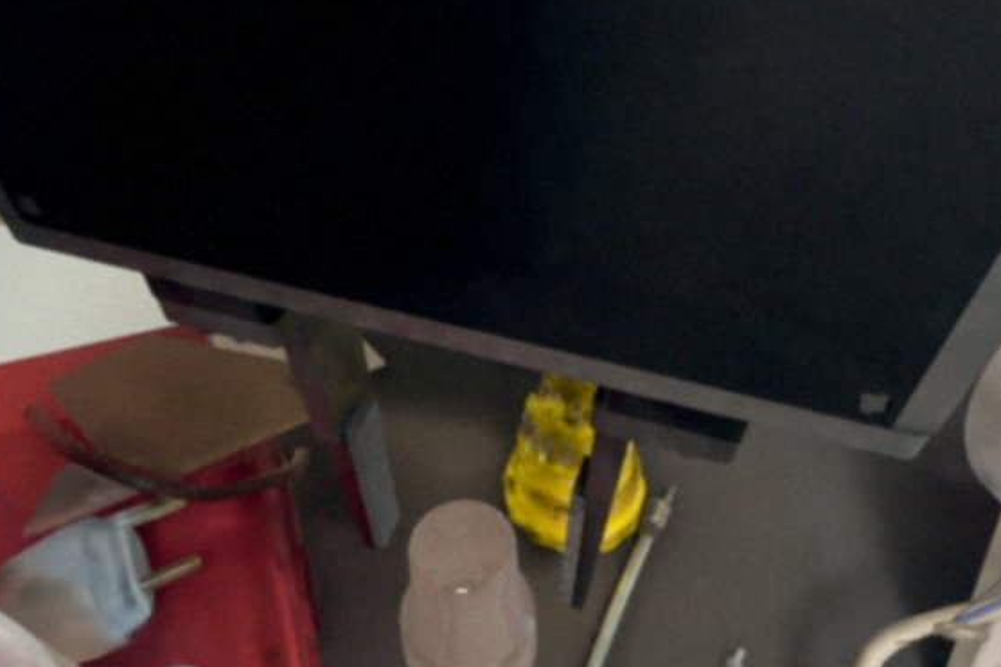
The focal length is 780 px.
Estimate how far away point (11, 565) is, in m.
0.205
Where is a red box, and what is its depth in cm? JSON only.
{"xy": [184, 425], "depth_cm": 21.9}
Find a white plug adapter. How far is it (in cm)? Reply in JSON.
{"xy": [97, 560], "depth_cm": 20.4}
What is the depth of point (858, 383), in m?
0.108
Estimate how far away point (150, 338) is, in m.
0.239
